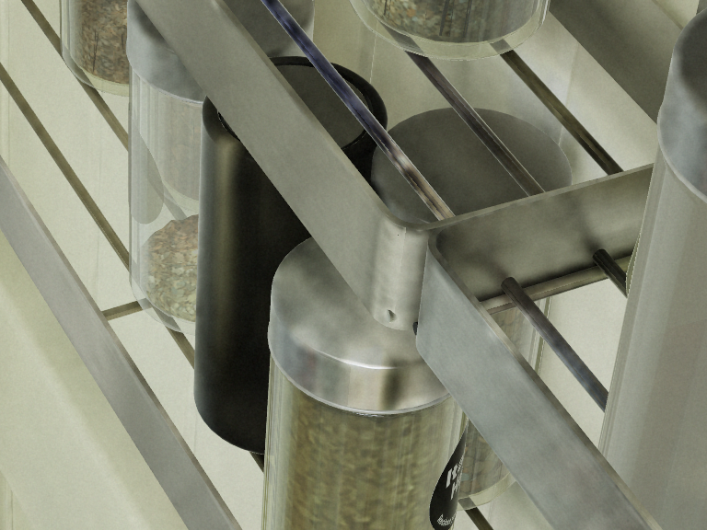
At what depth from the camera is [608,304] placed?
546 mm

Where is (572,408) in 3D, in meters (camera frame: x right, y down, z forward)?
(0.052, 0.034, 0.574)

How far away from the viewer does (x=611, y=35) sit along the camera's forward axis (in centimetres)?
50.8

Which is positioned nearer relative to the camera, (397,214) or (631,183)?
(631,183)

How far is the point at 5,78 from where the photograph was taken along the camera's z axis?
2.267 feet

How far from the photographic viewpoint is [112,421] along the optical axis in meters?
0.874

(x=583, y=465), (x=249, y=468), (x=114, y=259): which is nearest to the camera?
(x=583, y=465)

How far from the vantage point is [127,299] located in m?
0.844

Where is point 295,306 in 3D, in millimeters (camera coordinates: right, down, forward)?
(-12, 9, 490)

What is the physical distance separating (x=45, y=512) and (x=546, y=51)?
0.453m

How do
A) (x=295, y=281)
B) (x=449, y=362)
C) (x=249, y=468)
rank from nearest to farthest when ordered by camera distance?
(x=449, y=362) → (x=295, y=281) → (x=249, y=468)

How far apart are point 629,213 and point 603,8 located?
0.071 metres

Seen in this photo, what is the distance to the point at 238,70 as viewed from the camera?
0.475 metres

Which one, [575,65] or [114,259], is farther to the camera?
[114,259]

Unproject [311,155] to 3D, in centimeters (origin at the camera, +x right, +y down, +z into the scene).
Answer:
(-0.8, -2.1, 45.4)

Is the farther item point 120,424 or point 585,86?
point 120,424

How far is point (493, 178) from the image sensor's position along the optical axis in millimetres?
525

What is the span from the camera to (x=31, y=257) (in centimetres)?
63.3

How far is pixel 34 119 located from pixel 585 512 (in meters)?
0.318

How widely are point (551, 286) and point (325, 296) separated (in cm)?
6.0

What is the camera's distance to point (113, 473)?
85.5 centimetres

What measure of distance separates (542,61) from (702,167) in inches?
8.06

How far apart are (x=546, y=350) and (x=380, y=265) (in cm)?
14.7
